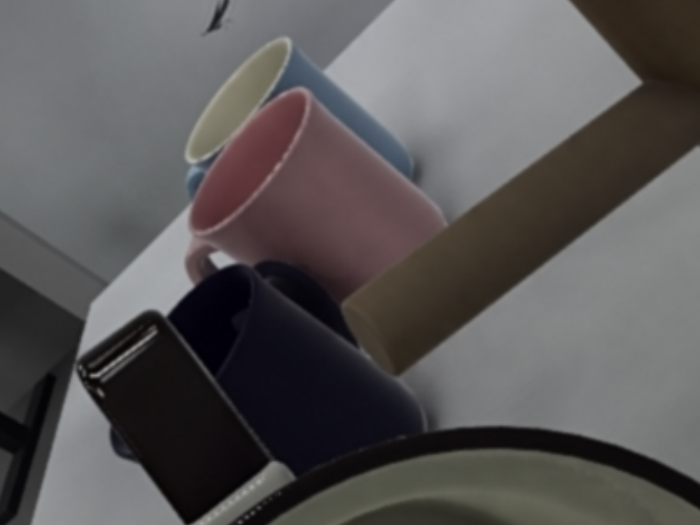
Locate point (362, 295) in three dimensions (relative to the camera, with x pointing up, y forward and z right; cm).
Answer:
(-0.5, 14.2, 0.2)

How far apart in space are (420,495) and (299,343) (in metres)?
0.25

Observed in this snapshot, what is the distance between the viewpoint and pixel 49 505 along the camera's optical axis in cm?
66.8

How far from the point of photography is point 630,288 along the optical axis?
0.36 meters

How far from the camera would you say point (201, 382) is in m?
0.12

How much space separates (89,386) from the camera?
0.380 feet

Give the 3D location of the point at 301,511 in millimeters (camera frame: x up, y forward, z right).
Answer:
(-25, 103, -5)

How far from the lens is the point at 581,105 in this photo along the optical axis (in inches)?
18.16

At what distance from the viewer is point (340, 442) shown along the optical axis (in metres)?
0.37

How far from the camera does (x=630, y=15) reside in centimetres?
14.6

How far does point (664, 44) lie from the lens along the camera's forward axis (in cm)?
14.8

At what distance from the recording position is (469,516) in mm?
187

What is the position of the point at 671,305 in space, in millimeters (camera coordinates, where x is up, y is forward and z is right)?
(-14, 341, 109)
